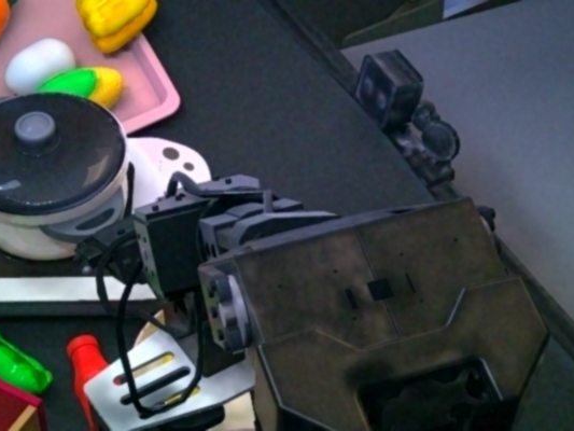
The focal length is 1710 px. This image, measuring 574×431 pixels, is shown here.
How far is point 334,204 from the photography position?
125.1 centimetres

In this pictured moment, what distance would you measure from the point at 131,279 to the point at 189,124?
1.555 feet

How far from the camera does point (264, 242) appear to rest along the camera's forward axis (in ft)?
2.097

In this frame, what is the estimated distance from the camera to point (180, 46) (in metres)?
1.369

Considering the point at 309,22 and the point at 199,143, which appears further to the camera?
the point at 309,22

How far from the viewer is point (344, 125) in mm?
1306

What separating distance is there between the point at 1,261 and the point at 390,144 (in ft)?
1.019

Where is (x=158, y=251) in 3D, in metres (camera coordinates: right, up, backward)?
(-0.059, -0.017, -0.785)

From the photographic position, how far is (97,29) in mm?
1328

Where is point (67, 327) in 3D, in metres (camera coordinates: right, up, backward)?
(-0.152, -0.077, -1.176)

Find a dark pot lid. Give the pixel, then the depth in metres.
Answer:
(19, 137), 1.131 metres

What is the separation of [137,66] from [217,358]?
17.78 inches

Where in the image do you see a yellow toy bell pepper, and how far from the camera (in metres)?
(115, 38), 1.338 metres

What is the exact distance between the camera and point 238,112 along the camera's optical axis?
1.317m

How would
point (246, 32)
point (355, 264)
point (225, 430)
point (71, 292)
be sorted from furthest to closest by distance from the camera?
point (246, 32), point (71, 292), point (225, 430), point (355, 264)

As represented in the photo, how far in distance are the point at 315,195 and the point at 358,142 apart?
6.4cm

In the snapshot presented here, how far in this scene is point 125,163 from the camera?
3.772 feet

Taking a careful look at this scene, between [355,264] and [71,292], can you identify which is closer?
[355,264]

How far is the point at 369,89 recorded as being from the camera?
1.291 m
